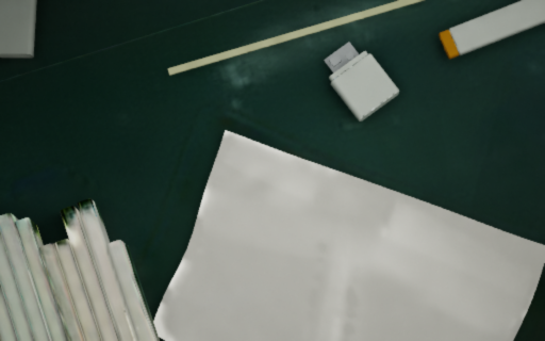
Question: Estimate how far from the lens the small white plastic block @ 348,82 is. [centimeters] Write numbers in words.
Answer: One hundred thirty-four centimetres

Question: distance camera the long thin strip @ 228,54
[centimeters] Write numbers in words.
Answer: One hundred thirty-six centimetres

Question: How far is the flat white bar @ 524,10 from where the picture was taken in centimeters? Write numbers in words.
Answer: One hundred thirty-five centimetres

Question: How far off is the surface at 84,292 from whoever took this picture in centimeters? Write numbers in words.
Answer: One hundred twenty-nine centimetres

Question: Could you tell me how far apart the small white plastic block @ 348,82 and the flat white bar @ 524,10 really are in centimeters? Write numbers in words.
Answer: Sixteen centimetres

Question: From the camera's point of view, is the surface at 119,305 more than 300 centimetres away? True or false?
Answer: False

